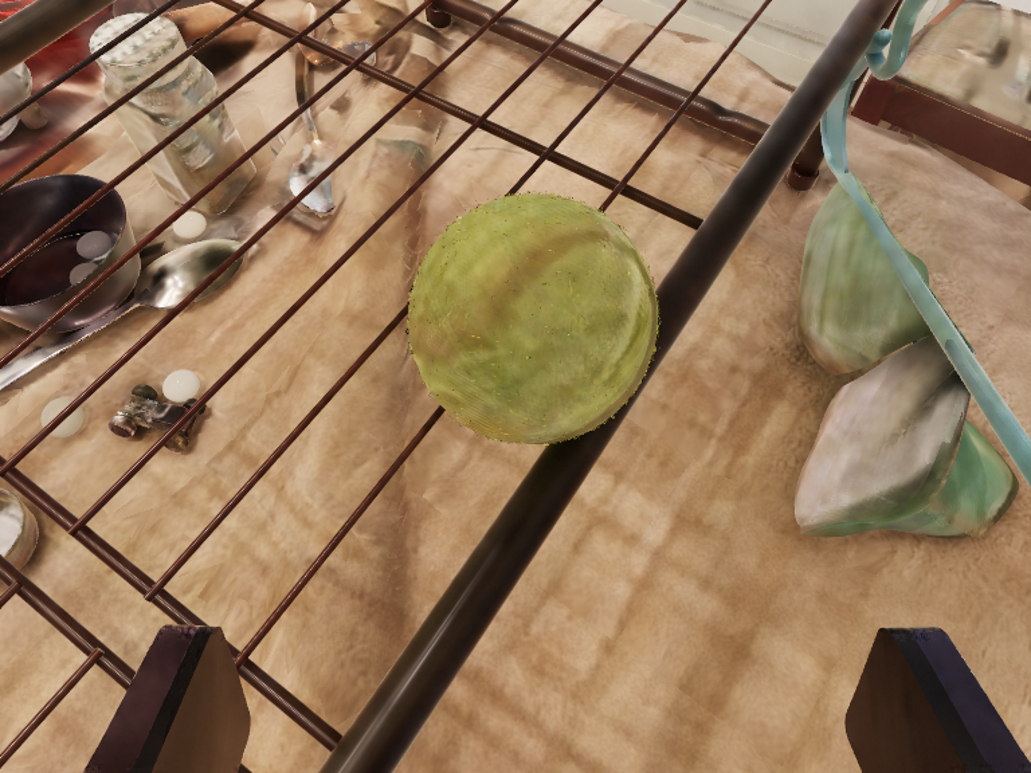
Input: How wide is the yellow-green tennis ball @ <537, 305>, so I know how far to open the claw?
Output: Around 6.1 centimetres
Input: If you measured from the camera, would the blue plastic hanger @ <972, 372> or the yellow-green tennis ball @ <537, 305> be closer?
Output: The yellow-green tennis ball
